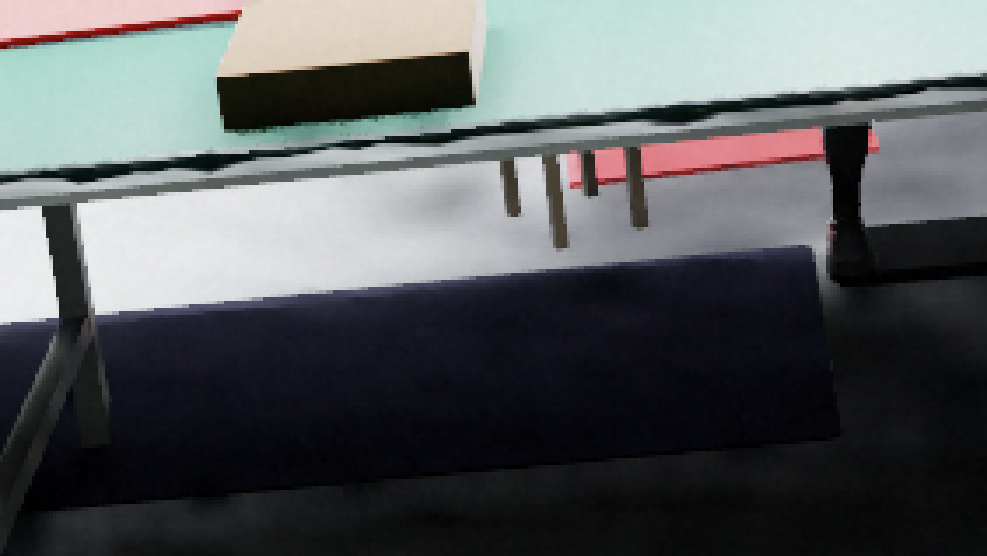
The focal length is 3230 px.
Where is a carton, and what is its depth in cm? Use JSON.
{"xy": [257, 71], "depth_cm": 327.4}
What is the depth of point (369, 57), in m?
3.269
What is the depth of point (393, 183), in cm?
531.2
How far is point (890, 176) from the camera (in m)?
5.030
